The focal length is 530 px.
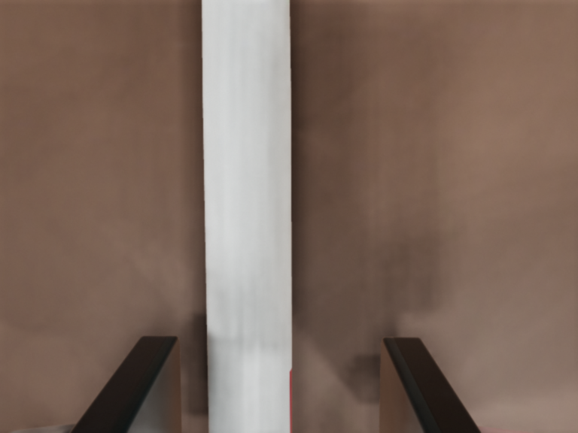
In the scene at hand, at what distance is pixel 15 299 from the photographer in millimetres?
104

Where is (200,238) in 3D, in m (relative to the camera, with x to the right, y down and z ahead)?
(-0.017, 0.004, 0.103)

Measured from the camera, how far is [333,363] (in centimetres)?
10.8

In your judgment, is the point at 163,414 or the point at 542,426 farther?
the point at 542,426

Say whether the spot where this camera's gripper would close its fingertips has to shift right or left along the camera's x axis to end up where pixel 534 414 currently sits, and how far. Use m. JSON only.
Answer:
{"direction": "right", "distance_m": 0.052}

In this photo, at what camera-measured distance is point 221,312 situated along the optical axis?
0.090 m

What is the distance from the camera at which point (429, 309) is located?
0.106m

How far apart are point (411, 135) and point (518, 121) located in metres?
0.021

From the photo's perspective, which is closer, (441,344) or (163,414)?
(163,414)

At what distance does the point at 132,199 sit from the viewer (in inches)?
4.00

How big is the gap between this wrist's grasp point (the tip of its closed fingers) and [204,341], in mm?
18

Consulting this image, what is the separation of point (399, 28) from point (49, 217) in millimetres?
75

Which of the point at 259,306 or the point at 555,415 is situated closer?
the point at 259,306

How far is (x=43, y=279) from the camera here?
0.104m

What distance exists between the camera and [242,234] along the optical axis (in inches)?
3.42

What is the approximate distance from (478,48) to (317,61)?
0.098 ft

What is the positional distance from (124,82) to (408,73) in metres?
0.053

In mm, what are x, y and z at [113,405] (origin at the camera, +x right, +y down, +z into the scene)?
(-24, 26, 72)

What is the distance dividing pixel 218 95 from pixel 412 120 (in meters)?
0.038

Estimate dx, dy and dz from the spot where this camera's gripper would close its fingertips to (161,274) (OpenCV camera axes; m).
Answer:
(-0.023, -0.021, 0.002)

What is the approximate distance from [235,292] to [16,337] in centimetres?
4.9

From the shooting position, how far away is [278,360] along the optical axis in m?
0.092

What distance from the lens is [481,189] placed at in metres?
0.103

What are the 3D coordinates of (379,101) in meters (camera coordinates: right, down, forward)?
(0.017, -0.021, 0.100)
